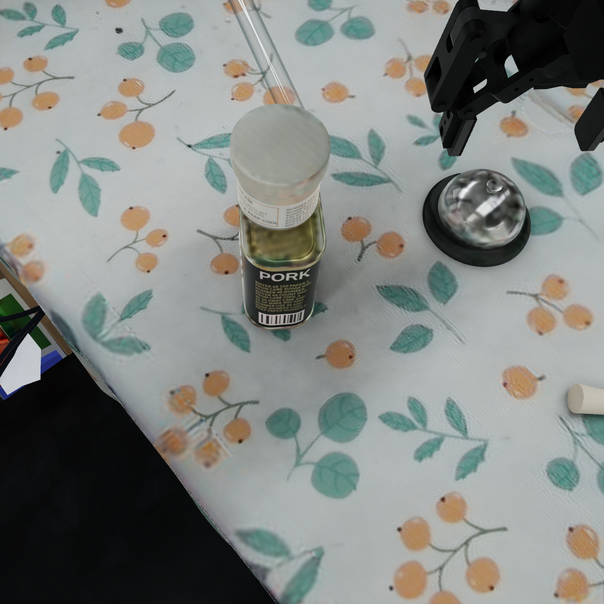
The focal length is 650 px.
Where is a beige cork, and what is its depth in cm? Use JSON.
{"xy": [586, 394], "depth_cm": 43.2}
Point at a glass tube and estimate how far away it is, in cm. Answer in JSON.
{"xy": [261, 56], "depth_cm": 54.5}
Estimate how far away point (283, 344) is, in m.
0.455
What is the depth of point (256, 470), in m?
0.417
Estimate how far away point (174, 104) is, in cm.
54.0
